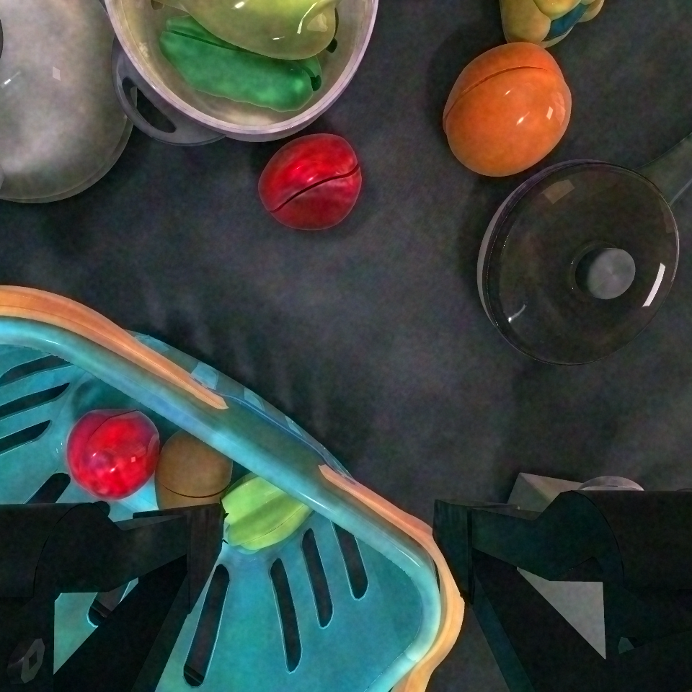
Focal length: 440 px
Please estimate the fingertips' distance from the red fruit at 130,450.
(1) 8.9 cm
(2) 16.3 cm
(2)
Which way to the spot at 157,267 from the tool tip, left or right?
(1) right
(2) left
(2)
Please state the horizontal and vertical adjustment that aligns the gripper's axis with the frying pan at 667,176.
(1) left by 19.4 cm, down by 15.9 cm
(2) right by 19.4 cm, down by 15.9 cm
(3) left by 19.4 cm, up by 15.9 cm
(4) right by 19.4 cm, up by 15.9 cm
(4)
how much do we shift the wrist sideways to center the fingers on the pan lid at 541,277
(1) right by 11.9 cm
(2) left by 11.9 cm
(1)
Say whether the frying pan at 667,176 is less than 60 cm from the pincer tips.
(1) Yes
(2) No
(1)
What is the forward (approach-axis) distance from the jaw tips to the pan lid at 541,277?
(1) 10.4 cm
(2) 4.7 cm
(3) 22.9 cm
(1)
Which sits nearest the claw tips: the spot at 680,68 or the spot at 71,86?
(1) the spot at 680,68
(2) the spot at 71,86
(2)
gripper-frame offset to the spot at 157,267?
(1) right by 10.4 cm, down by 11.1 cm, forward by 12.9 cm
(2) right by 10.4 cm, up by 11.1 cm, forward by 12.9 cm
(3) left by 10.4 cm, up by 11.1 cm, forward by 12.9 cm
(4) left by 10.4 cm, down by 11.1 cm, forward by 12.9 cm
(3)
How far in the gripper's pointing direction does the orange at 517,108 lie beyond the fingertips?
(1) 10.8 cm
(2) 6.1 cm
(2)
